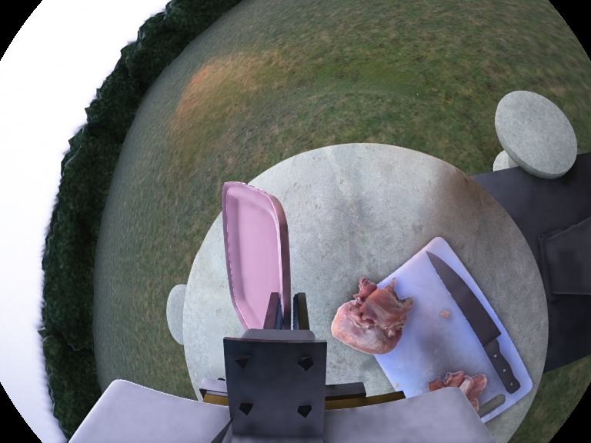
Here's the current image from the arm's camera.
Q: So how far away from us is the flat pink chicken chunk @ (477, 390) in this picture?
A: Around 192 mm.
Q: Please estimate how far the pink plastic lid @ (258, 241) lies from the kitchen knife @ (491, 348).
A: Around 337 mm.
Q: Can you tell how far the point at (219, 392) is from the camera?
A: Around 70 mm.
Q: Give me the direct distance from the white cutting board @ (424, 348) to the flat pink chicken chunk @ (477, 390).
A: Around 115 mm.
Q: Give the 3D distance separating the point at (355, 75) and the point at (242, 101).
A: Around 972 mm.
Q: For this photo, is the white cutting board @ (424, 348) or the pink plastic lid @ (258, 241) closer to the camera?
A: The pink plastic lid.
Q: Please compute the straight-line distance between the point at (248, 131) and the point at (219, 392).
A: Around 1635 mm.
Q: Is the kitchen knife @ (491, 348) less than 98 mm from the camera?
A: No.
